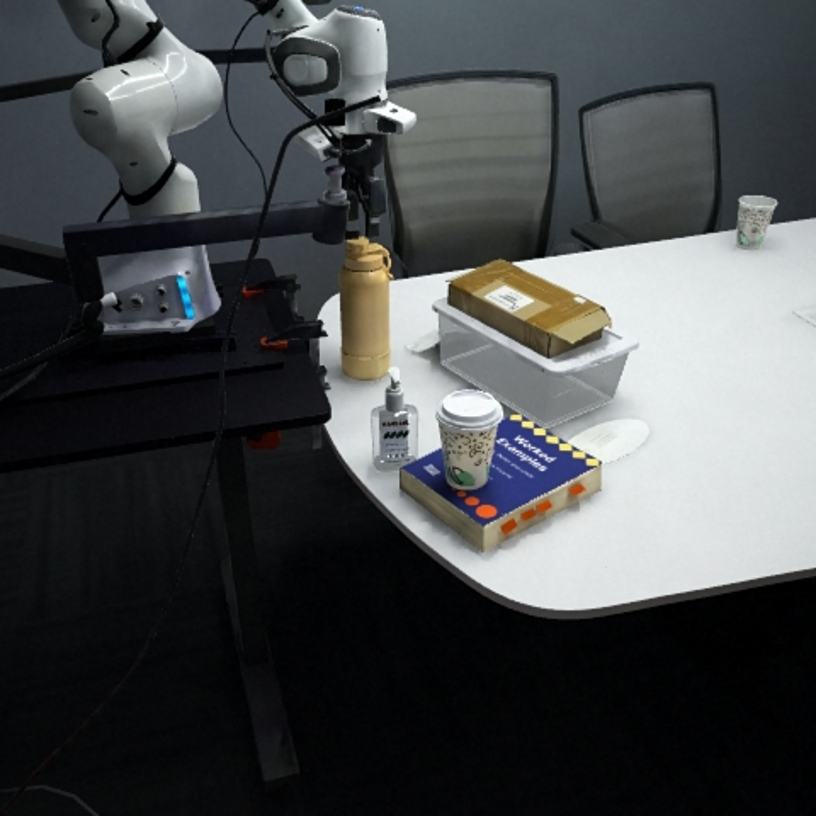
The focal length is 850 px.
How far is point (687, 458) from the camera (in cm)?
134.6
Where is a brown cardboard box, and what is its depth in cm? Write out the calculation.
Pixel: (519, 301)
Edges: (461, 275), (592, 341)
Apparent span = sqrt((592 - 461)**2 + (341 - 275)**2) = 147 px
Physical span ~ 27.1 cm
Distance = focal length * physical span / apparent span = 850 * 27.1 / 147 = 156.7 cm
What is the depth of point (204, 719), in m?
1.838
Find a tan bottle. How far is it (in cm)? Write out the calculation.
Pixel: (359, 308)
Edges: (340, 323), (388, 321)
Apparent span = sqrt((388 - 340)**2 + (323 - 321)**2) = 48 px
Physical span ~ 8.8 cm
Distance = focal length * physical span / apparent span = 850 * 8.8 / 48 = 155.8 cm
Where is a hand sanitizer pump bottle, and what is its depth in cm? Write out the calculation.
Pixel: (395, 422)
Edges: (370, 419), (417, 419)
Apparent span = 417 - 370 = 47 px
Physical span ~ 7.1 cm
Distance = focal length * physical span / apparent span = 850 * 7.1 / 47 = 128.4 cm
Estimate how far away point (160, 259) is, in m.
1.320
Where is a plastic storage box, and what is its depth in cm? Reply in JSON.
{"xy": [558, 396], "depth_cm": 139.4}
